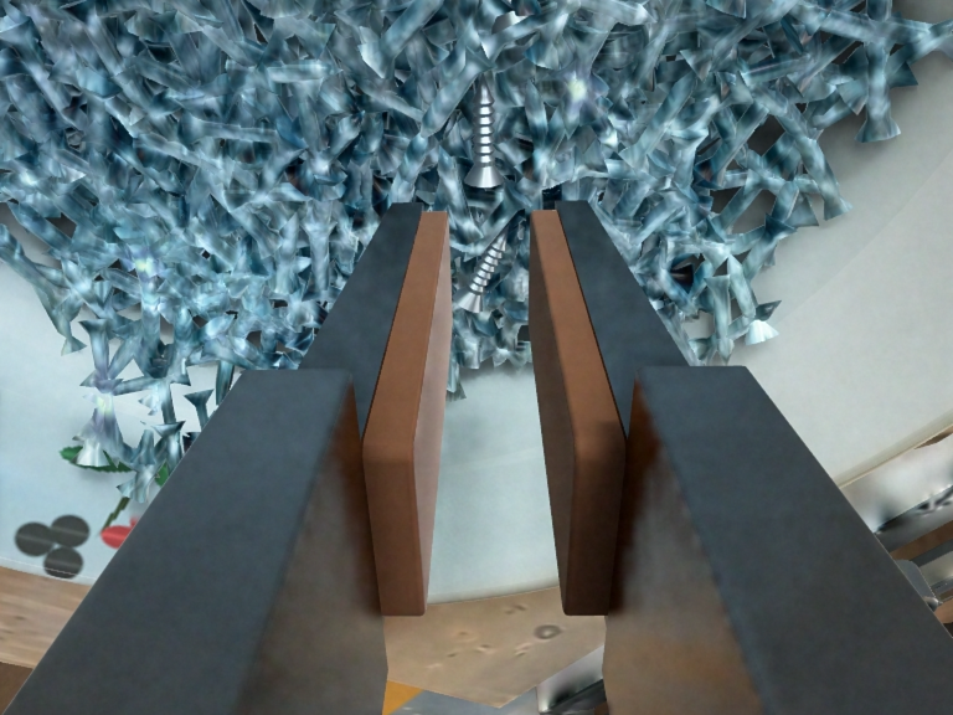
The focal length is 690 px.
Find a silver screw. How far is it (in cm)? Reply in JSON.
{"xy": [485, 149], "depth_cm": 9.0}
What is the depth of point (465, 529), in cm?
12.3
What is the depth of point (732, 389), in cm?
3.5
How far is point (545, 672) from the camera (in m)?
0.213
